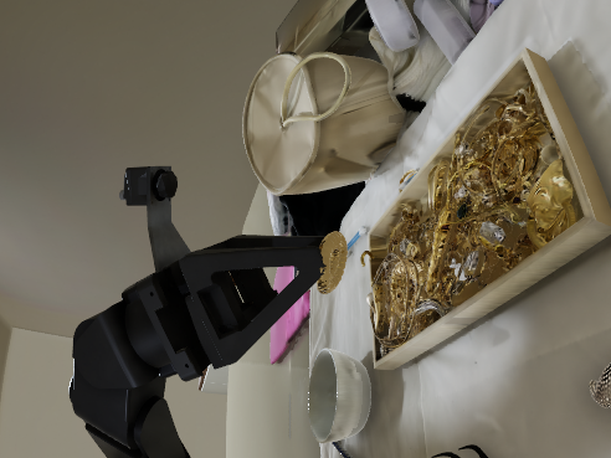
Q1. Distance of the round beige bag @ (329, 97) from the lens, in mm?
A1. 407 mm

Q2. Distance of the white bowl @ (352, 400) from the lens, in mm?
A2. 341 mm

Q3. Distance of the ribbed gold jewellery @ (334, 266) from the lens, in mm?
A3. 272 mm

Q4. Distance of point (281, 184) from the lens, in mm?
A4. 469 mm

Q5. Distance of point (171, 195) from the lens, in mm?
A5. 288 mm

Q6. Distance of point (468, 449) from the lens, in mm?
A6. 219 mm

